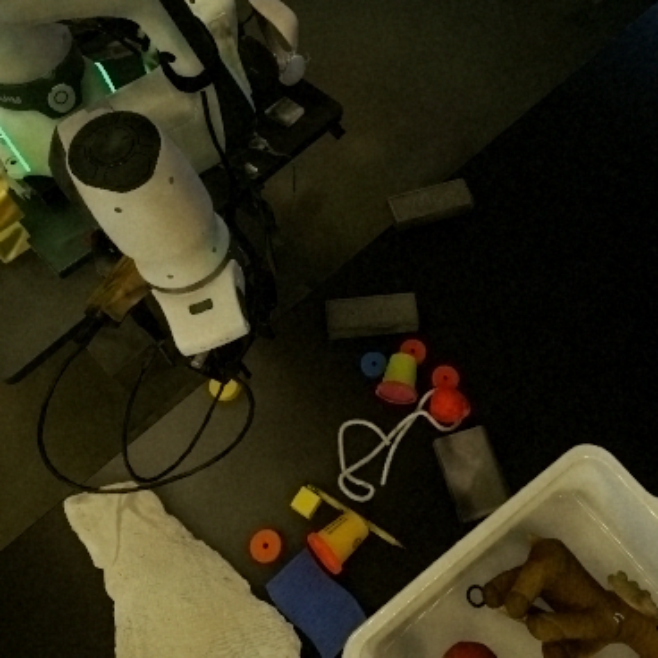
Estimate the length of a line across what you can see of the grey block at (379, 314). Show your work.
Physical size ≈ 12.5 cm
Endpoints: (327, 319), (418, 311)
Apparent size = √((418 − 327)² + (319 − 311)²) = 91 px
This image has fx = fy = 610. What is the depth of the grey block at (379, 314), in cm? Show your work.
Depth = focal length × physical size / apparent size = 610 × 12.5 / 91 = 83.8 cm
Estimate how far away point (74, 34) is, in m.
0.940
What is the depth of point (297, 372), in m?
0.822
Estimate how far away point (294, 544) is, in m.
0.720
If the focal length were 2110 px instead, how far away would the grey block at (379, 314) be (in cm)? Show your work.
Depth = focal length × physical size / apparent size = 2110 × 12.5 / 91 = 289.8 cm
